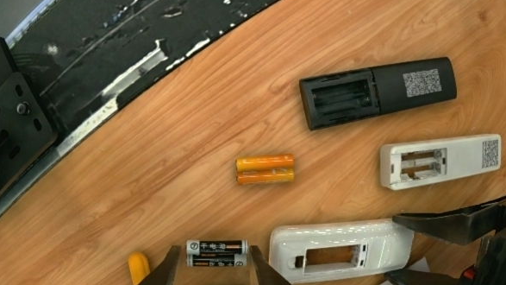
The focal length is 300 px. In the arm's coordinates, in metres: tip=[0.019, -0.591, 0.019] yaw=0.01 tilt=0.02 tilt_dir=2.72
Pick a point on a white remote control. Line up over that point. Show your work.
White remote control: at (407, 173)
Where the gripper would land: (217, 260)
Gap right in the image ≈ 0.160 m
Gap up in the image ≈ 0.058 m
Image right, in the arm's axes = (cos(yaw), sin(yaw)) = (cos(0.01), sin(0.01)) = (1.000, 0.010)
Image up, in the arm's axes = (-sin(yaw), cos(yaw)) = (-0.010, 1.000)
Move = gap right · image right + gap up · image up = 0.160 · (1.000, 0.010) + 0.058 · (-0.010, 1.000) = (0.159, 0.060) m
Goal = tip + move = (0.019, -0.591) + (0.159, 0.060) = (0.178, -0.531) m
Distance to move = √(0.159² + 0.060²) = 0.170 m
Lined up before moving (within 0.02 m)? 0.170 ≥ 0.02, so no
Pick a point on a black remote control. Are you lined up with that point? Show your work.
Black remote control: at (358, 90)
Where the gripper would land: (217, 260)
Gap right in the image ≈ 0.112 m
Gap up in the image ≈ 0.126 m
Image right, in the arm's axes = (cos(yaw), sin(yaw)) = (cos(0.01), sin(0.01)) = (1.000, 0.010)
Image up, in the arm's axes = (-sin(yaw), cos(yaw)) = (-0.010, 1.000)
Move = gap right · image right + gap up · image up = 0.112 · (1.000, 0.010) + 0.126 · (-0.010, 1.000) = (0.111, 0.127) m
Goal = tip + move = (0.019, -0.591) + (0.111, 0.127) = (0.130, -0.464) m
Distance to move = √(0.111² + 0.127²) = 0.169 m
Lined up (within 0.02 m)? 0.169 ≥ 0.02, so no
